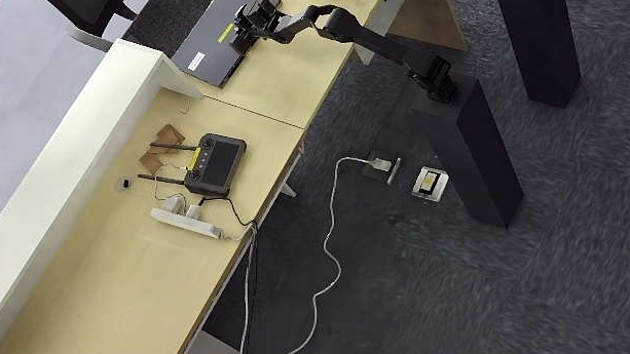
Operator: How far from the white power strip at (188,222) is the drawer at (386,8), in cm? Spell it out.
Robot: Ninety-one centimetres
Operator: How far from the spot at pixel (148,29) is the black electronic gadget at (215,162), in cm? Spell it out.
Robot: One hundred eleven centimetres
Operator: How far from the spot at pixel (310,39) is the spot at pixel (543,304), in cm? Spell it out.
Robot: One hundred thirteen centimetres
